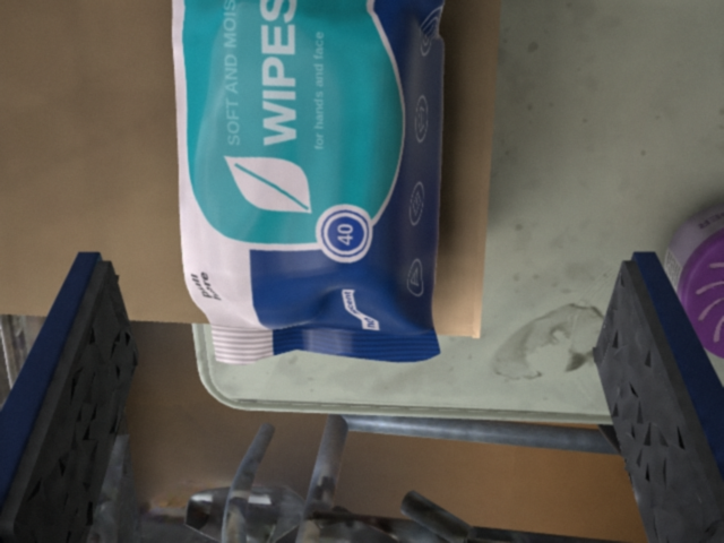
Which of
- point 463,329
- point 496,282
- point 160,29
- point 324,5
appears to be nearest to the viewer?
point 324,5

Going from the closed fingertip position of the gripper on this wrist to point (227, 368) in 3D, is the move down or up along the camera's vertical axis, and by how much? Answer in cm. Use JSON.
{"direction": "down", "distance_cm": 4.4}

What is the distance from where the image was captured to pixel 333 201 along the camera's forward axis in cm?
19.7

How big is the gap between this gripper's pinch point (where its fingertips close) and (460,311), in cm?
12.6

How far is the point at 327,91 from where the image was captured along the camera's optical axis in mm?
187

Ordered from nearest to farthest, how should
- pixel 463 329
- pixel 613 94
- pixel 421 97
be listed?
pixel 421 97
pixel 463 329
pixel 613 94

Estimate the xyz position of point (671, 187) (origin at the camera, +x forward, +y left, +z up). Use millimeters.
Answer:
(344, -139, 38)

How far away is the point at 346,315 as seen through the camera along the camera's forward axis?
22.7cm

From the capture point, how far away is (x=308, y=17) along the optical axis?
18.3cm

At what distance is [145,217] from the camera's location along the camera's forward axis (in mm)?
265

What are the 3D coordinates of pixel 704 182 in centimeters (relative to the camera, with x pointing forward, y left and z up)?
(34.1, -15.3, 4.0)

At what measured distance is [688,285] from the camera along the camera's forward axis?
0.310 m

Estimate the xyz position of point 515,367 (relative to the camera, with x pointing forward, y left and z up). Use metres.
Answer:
(0.385, -0.077, -0.048)

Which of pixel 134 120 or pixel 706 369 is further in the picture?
pixel 134 120

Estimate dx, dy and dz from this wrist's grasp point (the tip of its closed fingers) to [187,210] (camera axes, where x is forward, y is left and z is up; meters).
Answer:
(0.066, 0.048, 0.023)

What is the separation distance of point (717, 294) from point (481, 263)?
119 mm

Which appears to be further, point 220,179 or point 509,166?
point 509,166

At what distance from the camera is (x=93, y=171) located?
261 mm

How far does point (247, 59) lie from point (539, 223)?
205mm

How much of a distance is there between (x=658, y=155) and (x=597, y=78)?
44mm

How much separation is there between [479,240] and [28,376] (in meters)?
0.167

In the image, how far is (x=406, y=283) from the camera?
0.222 meters

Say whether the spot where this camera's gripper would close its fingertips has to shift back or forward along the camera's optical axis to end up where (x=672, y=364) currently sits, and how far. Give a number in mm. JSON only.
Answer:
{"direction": "back", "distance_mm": 26}

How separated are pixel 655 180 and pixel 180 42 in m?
0.232

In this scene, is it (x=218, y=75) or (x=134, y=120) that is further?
(x=134, y=120)

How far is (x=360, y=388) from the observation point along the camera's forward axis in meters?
0.400

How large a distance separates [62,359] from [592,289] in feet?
0.966
